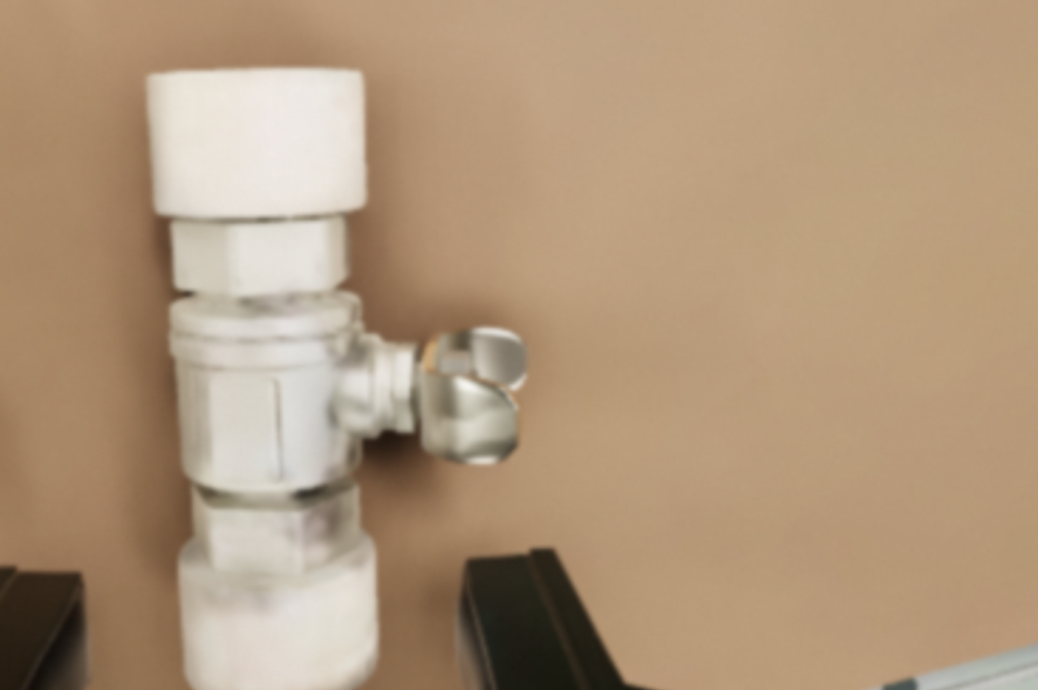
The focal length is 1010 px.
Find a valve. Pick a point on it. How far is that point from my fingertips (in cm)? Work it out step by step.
Where the fingertips would meet: at (280, 591), depth: about 17.4 cm
Valve: at (272, 154), depth: about 14.5 cm
Ahead = object depth - fingertip depth = 14.5 - 17.4 = -2.9 cm
Right of the fingertips: about 0.2 cm
Down from the fingertips: about -7.0 cm
Total distance = sqrt(ahead^2 + right^2 + down^2) = sqrt((-2.9)^2 + 0.2^2 + (-7.0)^2) = 7.6 cm
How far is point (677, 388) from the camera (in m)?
0.19
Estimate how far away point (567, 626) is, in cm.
14.0
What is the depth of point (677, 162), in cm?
18.0
